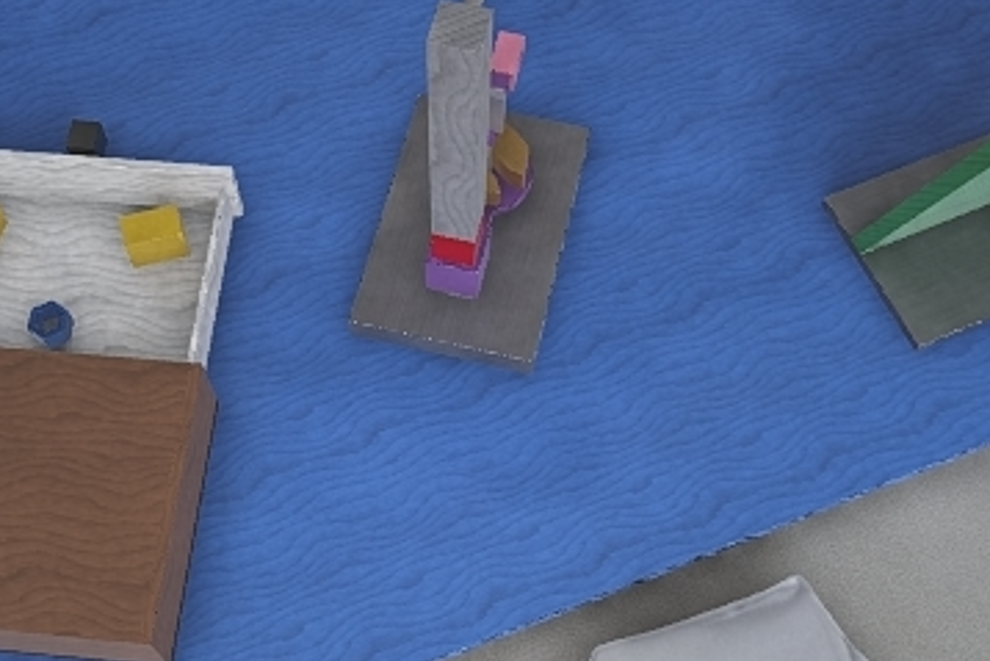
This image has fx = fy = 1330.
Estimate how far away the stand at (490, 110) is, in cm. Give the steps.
Physical size ≈ 9.8 cm
Opposite edges: (421, 94), (588, 134)
Apparent size = sqrt((588 - 421)^2 + (134 - 94)^2) = 172 px
Distance from the camera = focal length * physical size / apparent size = 1330 * 9.8 / 172 = 75.8 cm
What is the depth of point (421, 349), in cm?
71.2
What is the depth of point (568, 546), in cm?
66.8
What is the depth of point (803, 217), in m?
0.745
